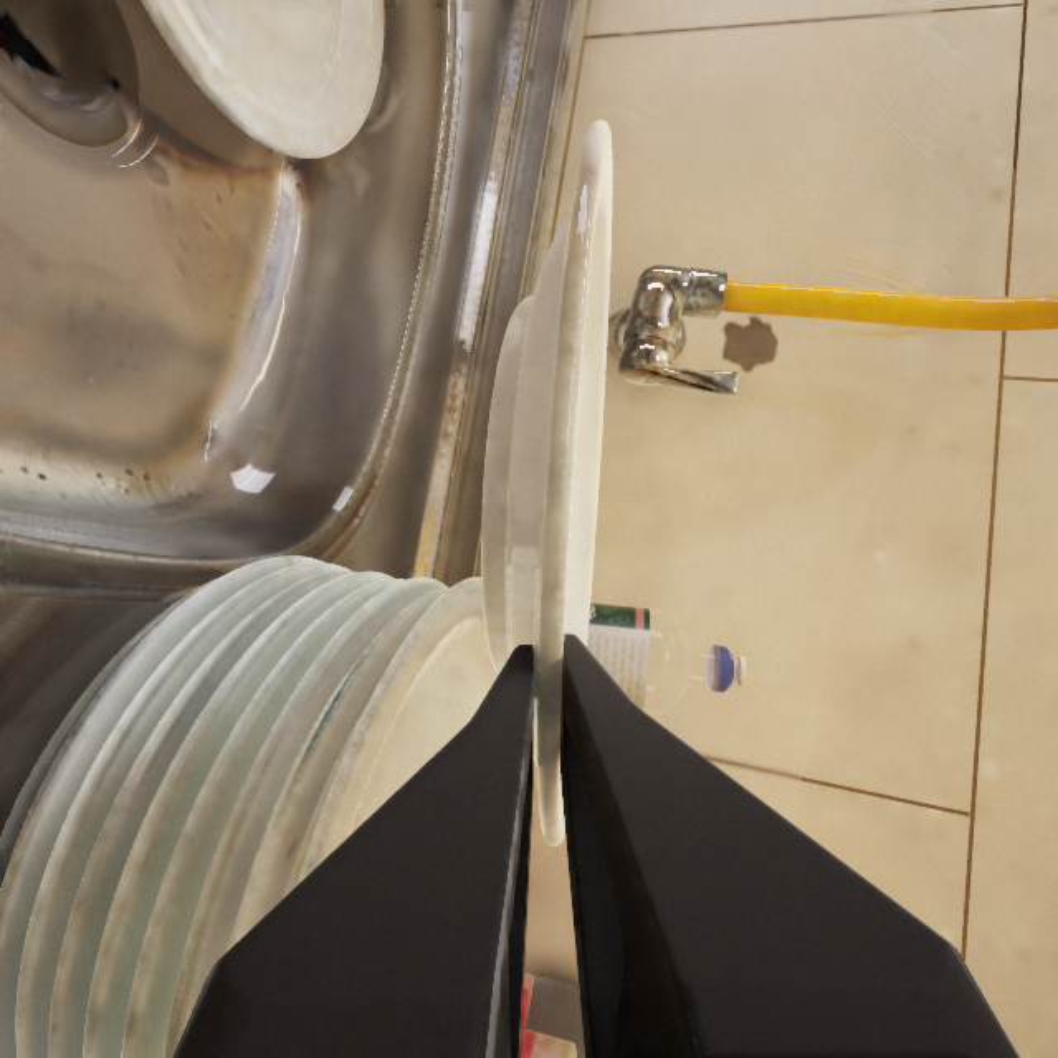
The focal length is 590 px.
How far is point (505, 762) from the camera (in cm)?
6.6
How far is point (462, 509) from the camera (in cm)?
47.2
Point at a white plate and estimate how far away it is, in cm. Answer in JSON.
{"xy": [572, 334], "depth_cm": 9.1}
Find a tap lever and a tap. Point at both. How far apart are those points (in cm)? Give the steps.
Tap lever: at (637, 357), depth: about 38.3 cm
Tap: at (653, 313), depth: about 38.4 cm
Gap in the image plane: about 3.2 cm
Depth gap = 38.4 - 38.3 = 0.1 cm
Straight-line distance = sqrt(gap in the image plane^2 + depth gap^2) = sqrt(3.2^2 + 0.1^2) = 3.2 cm
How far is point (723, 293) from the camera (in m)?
0.384
